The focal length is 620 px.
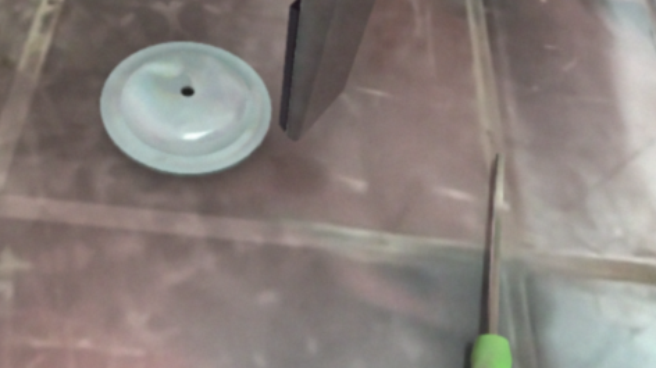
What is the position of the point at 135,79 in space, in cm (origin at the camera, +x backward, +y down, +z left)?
(-18.0, -3.1, 5.7)

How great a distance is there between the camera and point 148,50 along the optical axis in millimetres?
193

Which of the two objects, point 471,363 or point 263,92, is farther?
point 263,92

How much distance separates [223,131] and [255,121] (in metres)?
0.013

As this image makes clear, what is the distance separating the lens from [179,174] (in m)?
0.172

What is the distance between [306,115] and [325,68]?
0.016 meters

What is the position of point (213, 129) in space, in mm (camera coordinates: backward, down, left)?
(-175, -15, 33)

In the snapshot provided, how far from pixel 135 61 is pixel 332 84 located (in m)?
0.072

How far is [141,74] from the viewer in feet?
0.593

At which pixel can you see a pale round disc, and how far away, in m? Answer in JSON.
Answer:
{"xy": [223, 99], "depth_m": 0.181}

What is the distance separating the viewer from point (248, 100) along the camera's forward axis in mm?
187

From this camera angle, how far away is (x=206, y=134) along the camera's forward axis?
174mm

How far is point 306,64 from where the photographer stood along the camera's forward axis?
5.15 inches

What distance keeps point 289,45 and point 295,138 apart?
0.031 m

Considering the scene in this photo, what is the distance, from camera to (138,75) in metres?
0.181

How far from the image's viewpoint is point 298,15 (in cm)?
12.4
